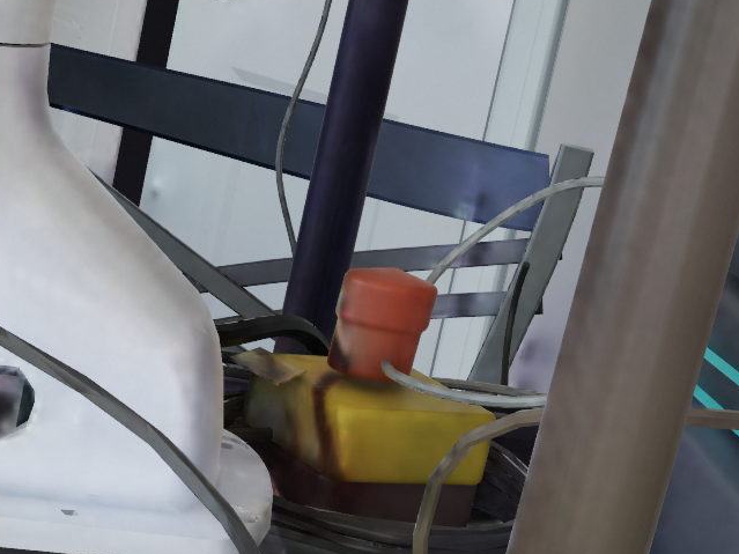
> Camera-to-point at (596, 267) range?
The depth is 0.391 metres.
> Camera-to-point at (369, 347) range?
The depth is 0.804 metres.
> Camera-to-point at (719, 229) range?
The depth is 0.381 metres.
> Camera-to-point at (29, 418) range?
The depth is 0.605 metres.
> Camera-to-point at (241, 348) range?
The depth is 1.491 metres.
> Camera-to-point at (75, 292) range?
The depth is 0.603 metres.
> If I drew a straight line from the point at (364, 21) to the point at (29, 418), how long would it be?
Around 0.381 metres.
